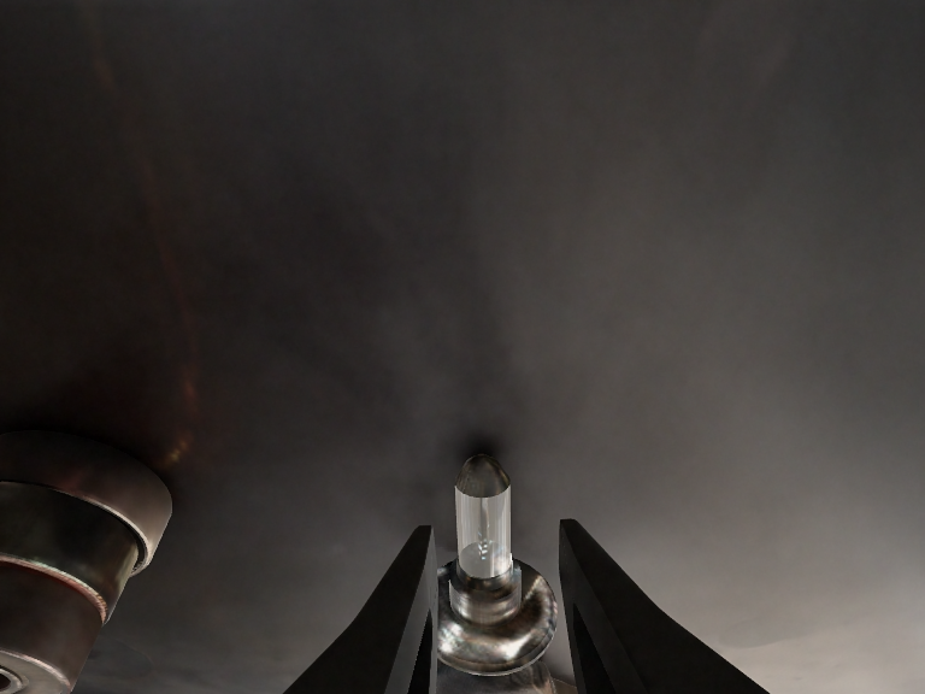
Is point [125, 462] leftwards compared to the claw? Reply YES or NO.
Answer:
YES
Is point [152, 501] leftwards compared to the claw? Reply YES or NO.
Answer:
YES
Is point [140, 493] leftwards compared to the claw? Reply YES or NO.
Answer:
YES
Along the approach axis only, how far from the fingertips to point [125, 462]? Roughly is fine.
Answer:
About 0.01 m along the axis.
